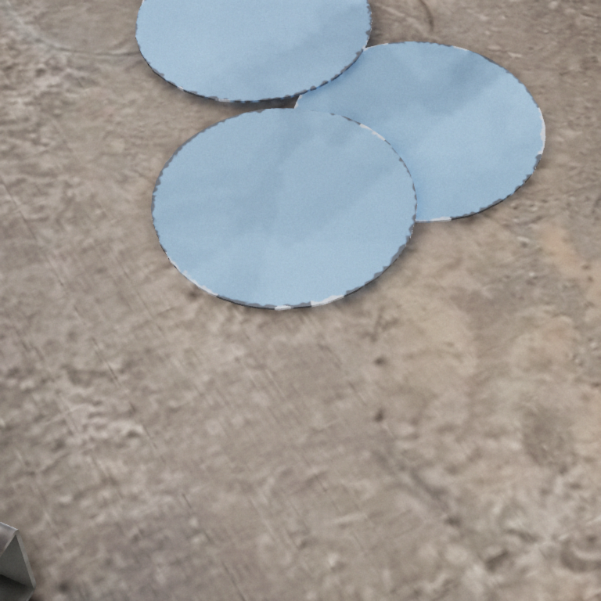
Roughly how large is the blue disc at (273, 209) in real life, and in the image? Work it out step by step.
Actual span ≈ 11.8 cm
Edge pixels: (151, 209), (417, 209)
Span in pixels = 417 − 151 = 266 px
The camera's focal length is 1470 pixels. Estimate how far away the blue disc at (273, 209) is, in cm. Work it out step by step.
Distance = focal length × actual span / span in pixels = 1470 × 11.8 / 266 = 65.2 cm
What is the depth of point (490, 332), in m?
0.613
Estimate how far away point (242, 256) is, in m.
0.637
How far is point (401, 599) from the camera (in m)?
0.537
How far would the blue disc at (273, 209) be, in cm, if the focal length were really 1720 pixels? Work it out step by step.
Distance = focal length × actual span / span in pixels = 1720 × 11.8 / 266 = 76.3 cm
